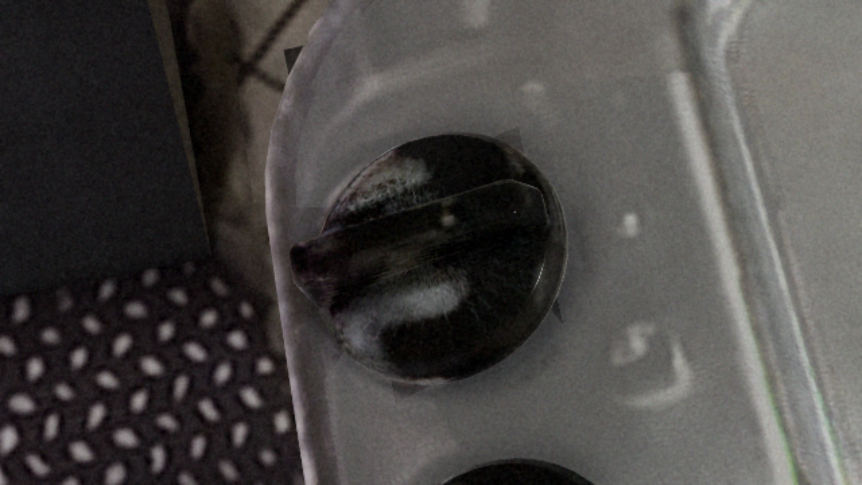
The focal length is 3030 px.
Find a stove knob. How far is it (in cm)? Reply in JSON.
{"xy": [473, 259], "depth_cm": 51.4}
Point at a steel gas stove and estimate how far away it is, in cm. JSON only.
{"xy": [692, 39], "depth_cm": 53.9}
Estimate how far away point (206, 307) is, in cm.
149.3
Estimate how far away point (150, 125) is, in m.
1.381
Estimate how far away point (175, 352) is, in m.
1.483
